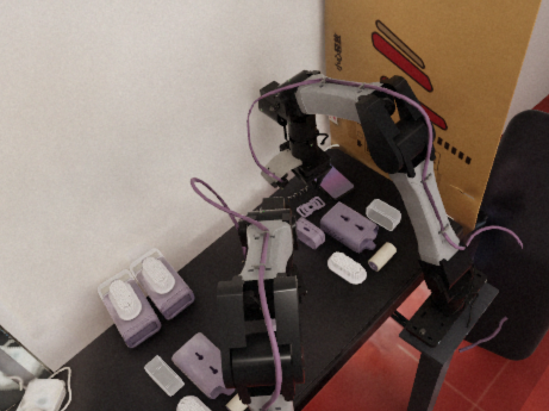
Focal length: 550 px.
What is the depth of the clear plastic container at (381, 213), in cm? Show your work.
Actual size ≈ 7.7 cm
Endpoints: (369, 205), (398, 223)
Size in the image = √((398 − 369)² + (223 − 205)²) = 34 px
Distance from the camera = focal length × actual size ÷ size in the image = 550 × 7.7 ÷ 34 = 124.6 cm
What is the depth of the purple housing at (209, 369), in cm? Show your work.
Actual size ≈ 13.1 cm
Endpoints: (184, 344), (233, 392)
Size in the image = √((233 − 184)² + (392 − 344)²) = 69 px
Distance from the camera = focal length × actual size ÷ size in the image = 550 × 13.1 ÷ 69 = 104.4 cm
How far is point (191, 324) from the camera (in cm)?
112.2
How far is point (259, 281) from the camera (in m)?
0.625
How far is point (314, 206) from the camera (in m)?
1.286
